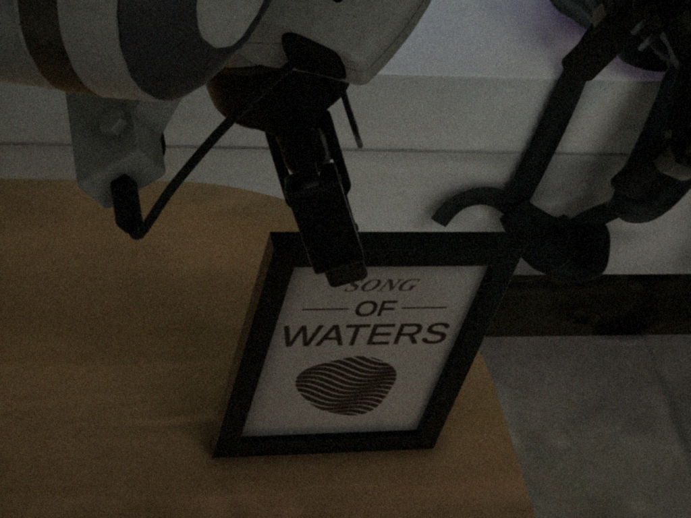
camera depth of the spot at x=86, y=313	45 in
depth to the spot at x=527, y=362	71 in
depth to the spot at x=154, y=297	45 in
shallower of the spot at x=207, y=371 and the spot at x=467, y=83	the spot at x=207, y=371
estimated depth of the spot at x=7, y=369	43 in
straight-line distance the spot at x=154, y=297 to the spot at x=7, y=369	5 in
